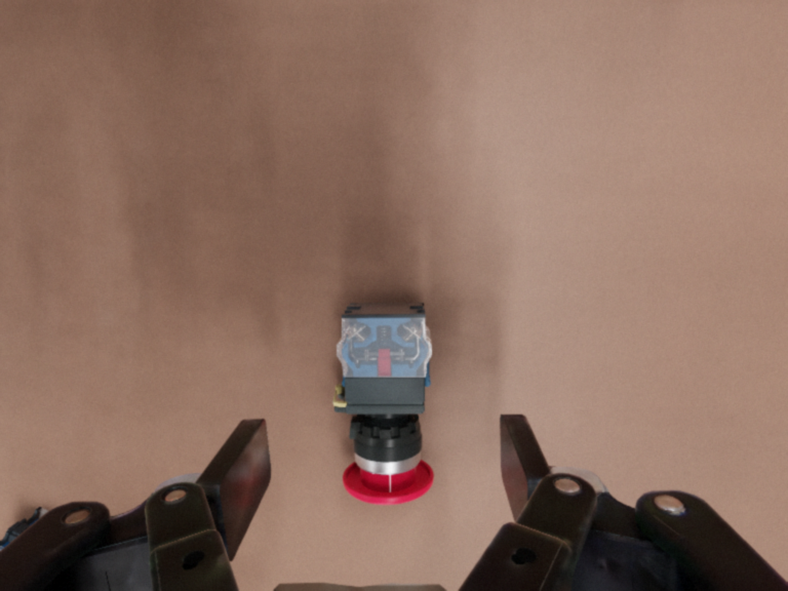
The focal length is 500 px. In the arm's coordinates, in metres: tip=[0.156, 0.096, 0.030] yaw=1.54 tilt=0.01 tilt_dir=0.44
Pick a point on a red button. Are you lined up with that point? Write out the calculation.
Red button: pixel (383, 435)
Going straight down, the gripper lands at: (392, 393)
Gap right in the image ~ -0.004 m
Gap up in the image ~ -0.017 m
Image right, in the arm's axes = (cos(yaw), sin(yaw)) = (cos(1.54), sin(1.54)) = (0.031, 1.000)
Image up, in the arm's axes = (-sin(yaw), cos(yaw)) = (-1.000, 0.031)
Move = gap right * image right + gap up * image up = -0.004 * (0.031, 1.000) + (-0.017) * (-1.000, 0.031) = (0.017, -0.005) m
Target = tip + move = (0.156, 0.096) + (0.017, -0.005) = (0.173, 0.091) m
Distance to move = sqrt(0.017**2 + (-0.005)**2) = 0.018 m
Lined up (within 0.02 m)? 0.018 < 0.02, so yes
